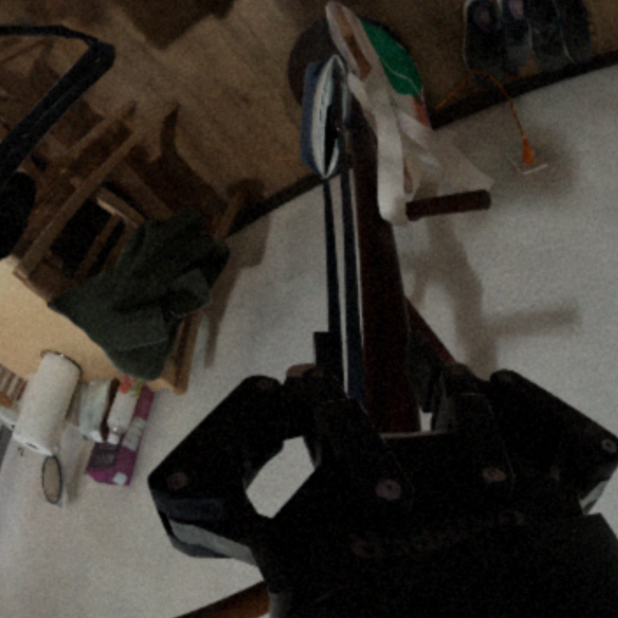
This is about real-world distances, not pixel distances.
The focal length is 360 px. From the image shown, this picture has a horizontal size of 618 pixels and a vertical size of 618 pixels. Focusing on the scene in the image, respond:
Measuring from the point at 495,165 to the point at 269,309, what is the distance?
678 mm

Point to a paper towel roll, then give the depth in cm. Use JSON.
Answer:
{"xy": [37, 434], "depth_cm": 77.2}

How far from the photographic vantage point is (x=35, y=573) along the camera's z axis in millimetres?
912

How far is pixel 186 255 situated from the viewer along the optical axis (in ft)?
2.598

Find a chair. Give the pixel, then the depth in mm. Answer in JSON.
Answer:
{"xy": [127, 186], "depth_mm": 879}

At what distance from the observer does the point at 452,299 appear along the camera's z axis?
620 millimetres

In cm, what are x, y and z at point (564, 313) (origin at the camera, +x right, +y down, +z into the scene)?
(39.6, 0.4, 46.8)

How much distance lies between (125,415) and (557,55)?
1695 millimetres

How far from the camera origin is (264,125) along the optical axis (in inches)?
45.27

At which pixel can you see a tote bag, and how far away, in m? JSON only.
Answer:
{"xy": [409, 132], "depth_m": 0.397}

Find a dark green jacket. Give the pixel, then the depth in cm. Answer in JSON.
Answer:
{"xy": [129, 330], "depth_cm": 60.0}

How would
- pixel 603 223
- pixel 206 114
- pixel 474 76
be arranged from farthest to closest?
pixel 206 114 > pixel 474 76 > pixel 603 223

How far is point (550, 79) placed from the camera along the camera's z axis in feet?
2.635

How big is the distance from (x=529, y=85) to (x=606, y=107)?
1.001 ft

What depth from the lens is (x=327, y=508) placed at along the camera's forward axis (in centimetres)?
7.2

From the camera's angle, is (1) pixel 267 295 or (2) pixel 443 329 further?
(1) pixel 267 295

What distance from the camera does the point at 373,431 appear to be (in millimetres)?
88

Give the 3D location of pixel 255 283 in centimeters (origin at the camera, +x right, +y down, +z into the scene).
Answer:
(-15.8, -7.5, 106.5)

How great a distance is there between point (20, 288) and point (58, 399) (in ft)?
1.175

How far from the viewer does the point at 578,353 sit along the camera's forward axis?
1.383 feet

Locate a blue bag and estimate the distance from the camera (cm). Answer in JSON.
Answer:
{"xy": [334, 111], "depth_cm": 39.1}
